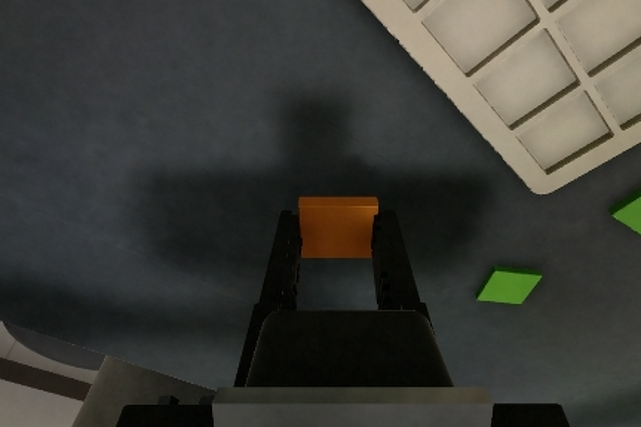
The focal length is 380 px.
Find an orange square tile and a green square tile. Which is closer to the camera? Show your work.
Orange square tile: at (318, 221), depth ≈ 12.8 cm
Green square tile: at (634, 214), depth ≈ 17.1 cm
Depths: 12.8 < 17.1
Answer: orange square tile
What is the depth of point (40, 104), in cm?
14.7
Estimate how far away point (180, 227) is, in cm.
18.8
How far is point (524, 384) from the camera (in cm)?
28.7
